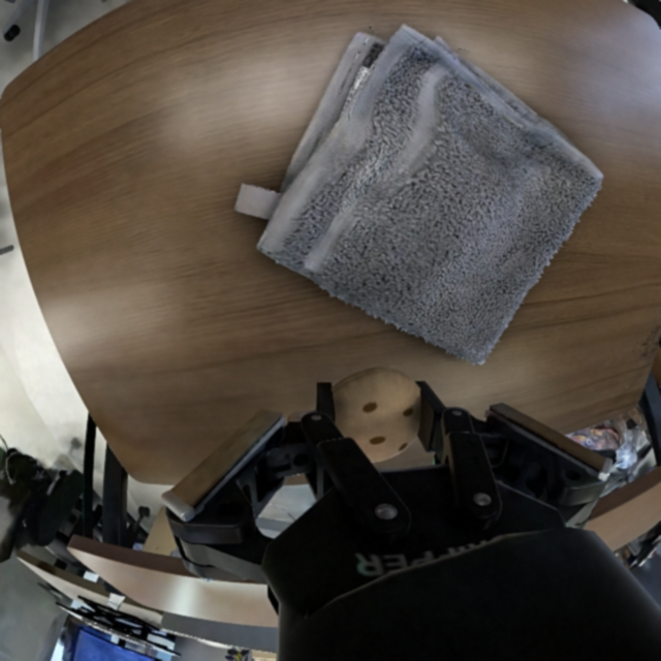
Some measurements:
Query: displacement to the grey towel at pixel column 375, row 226, fingertip origin, gripper axes
Round it. Use a full sentence.
Result: For the tool tip to get to the grey towel, move it 1 cm to the right, 9 cm up and 3 cm forward.
